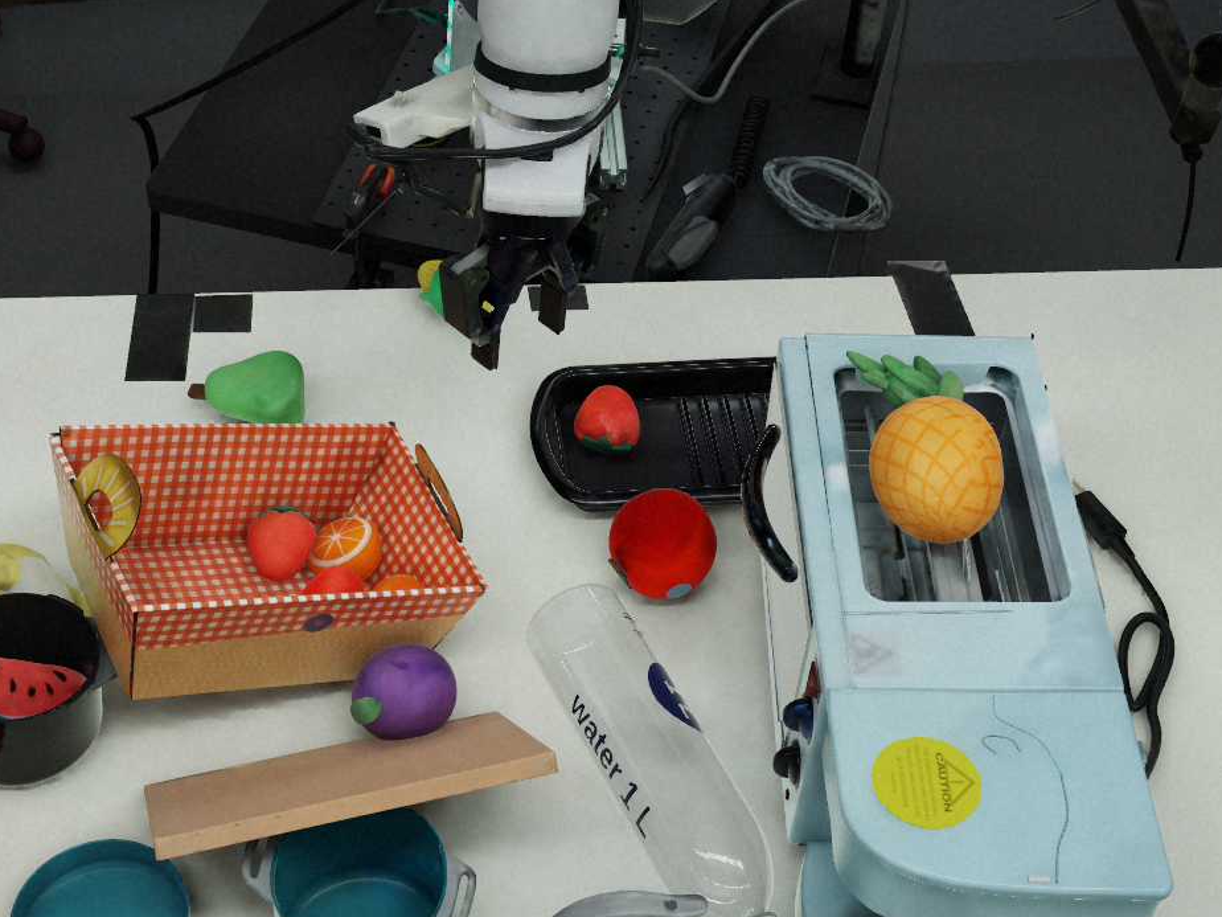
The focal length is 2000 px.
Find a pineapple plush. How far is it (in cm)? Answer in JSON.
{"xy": [960, 488], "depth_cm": 124.7}
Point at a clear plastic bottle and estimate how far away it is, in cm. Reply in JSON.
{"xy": [638, 768], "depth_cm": 131.9}
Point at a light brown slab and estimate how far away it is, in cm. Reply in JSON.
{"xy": [199, 811], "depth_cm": 125.7}
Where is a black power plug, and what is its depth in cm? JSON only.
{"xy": [1108, 525], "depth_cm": 154.3}
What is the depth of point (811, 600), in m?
1.253
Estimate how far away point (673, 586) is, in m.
1.469
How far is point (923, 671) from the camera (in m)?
1.206
